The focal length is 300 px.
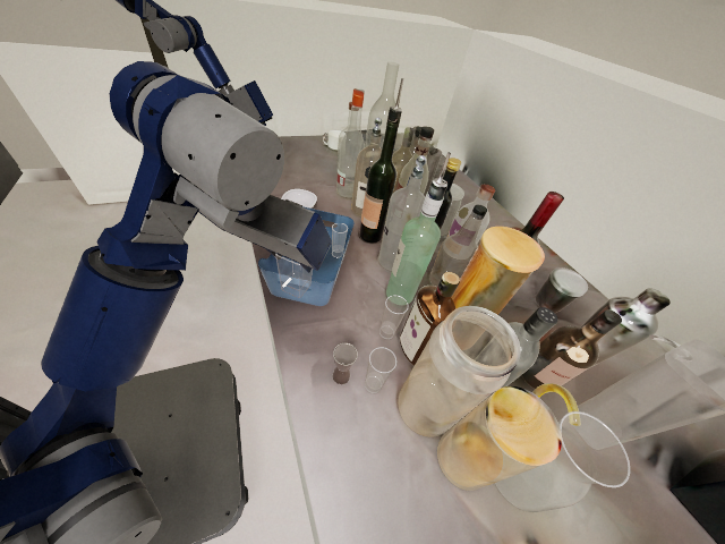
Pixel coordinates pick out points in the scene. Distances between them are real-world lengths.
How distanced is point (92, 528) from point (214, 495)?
820mm

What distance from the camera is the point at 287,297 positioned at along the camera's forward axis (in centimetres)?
66.4

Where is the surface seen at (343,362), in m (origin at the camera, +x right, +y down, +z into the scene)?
(-0.035, 0.168, 0.550)

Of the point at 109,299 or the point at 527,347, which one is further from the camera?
the point at 527,347

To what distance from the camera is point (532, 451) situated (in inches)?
13.11

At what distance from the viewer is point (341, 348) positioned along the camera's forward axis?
52.9cm

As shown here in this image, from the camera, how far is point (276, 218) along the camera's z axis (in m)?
0.318

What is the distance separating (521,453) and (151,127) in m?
0.441

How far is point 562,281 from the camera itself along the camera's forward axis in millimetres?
701

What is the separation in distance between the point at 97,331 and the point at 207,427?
0.935 metres

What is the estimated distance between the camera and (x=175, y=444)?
0.900 meters

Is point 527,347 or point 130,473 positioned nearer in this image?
point 130,473

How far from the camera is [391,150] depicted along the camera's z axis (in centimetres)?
67.3

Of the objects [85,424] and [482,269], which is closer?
[85,424]

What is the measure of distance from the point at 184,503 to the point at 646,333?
115.5 cm

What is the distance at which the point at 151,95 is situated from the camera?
0.161 metres

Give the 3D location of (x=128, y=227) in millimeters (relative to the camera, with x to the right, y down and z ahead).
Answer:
(-149, -29, 188)
